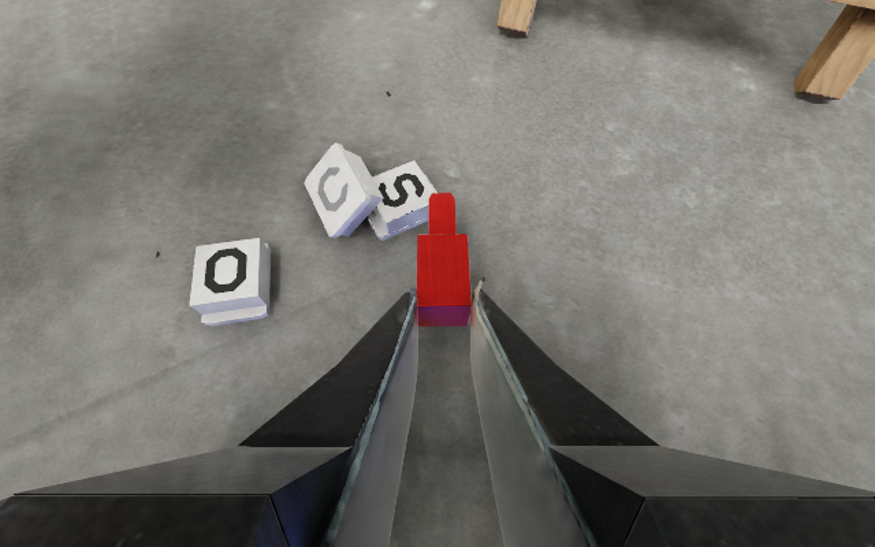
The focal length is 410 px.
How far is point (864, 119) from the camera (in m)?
0.193
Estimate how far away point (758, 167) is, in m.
0.178
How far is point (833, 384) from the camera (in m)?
0.135
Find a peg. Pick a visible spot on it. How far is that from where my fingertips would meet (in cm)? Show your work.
Where the fingertips would meet: at (443, 307), depth ≈ 11.1 cm
Peg: at (434, 283), depth ≈ 10.5 cm
Forward = object depth - fingertip depth = 10.5 - 11.1 = -0.6 cm
Right of the fingertips ≈ -0.3 cm
Down from the fingertips ≈ -0.7 cm
Distance = sqrt(forward^2 + right^2 + down^2) = sqrt((-0.6)^2 + (-0.3)^2 + (-0.7)^2) = 1.0 cm
